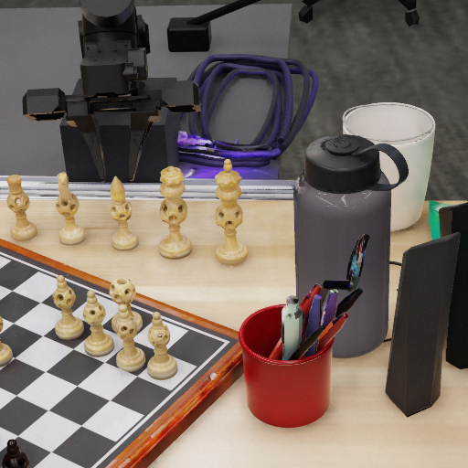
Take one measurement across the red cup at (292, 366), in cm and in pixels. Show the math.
Physical size ≈ 7.8 cm
Opposite edges: (244, 366), (331, 366)
Size in pixels = 331 - 244 = 87 px
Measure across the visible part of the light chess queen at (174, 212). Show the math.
Physical size ≈ 2.9 cm
Opposite edges: (160, 212), (187, 212)
Size in pixels = 187 - 160 = 27 px
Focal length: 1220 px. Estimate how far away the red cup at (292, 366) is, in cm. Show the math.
Distance = focal length * physical size / size in pixels = 1220 * 7.8 / 87 = 109.4 cm
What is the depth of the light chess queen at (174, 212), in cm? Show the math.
Distance = focal length * physical size / size in pixels = 1220 * 2.9 / 27 = 131.0 cm
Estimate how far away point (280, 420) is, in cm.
109.3
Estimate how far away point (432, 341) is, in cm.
107.6
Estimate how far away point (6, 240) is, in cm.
138.3
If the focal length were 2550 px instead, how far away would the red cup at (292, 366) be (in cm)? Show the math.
Distance = focal length * physical size / size in pixels = 2550 * 7.8 / 87 = 228.6 cm
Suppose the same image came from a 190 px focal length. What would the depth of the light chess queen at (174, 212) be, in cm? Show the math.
Distance = focal length * physical size / size in pixels = 190 * 2.9 / 27 = 20.4 cm
